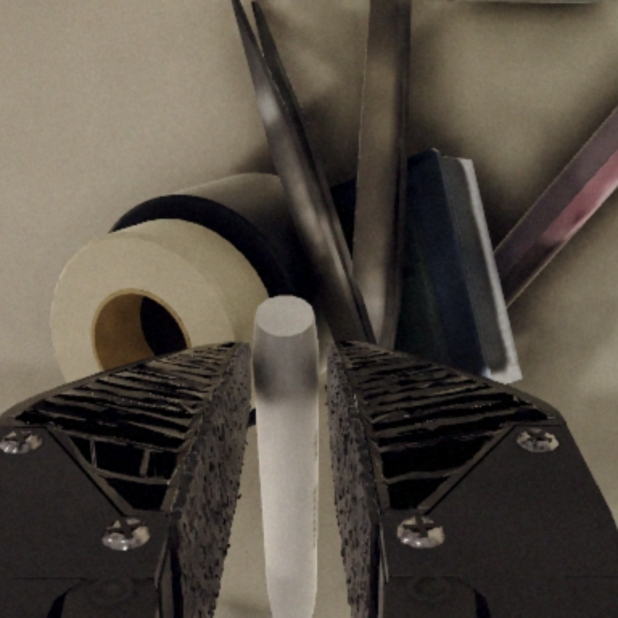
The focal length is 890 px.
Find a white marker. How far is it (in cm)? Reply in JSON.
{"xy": [284, 377], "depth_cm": 15.0}
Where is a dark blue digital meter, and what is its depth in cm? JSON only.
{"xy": [464, 282], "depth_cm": 17.4}
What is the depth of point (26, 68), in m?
0.239
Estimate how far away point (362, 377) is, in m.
0.128
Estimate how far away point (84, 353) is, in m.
0.189
